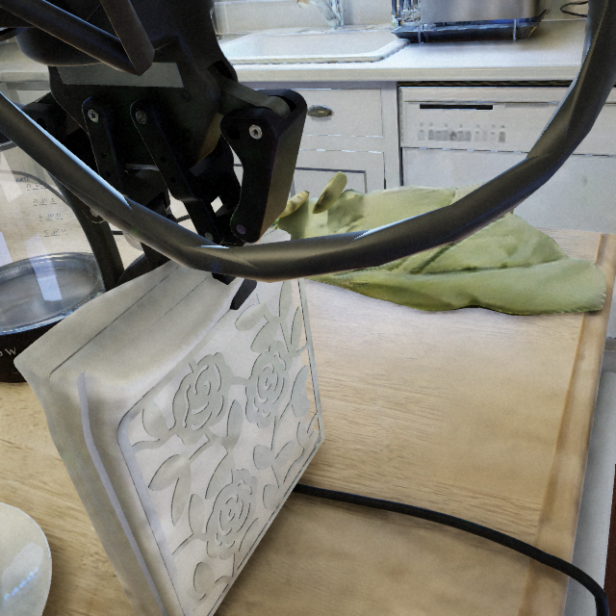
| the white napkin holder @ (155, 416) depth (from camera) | 27.4 cm |
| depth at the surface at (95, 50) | 12.7 cm |
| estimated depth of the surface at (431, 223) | 9.4 cm |
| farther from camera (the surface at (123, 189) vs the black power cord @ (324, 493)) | The black power cord @ (324, 493) |
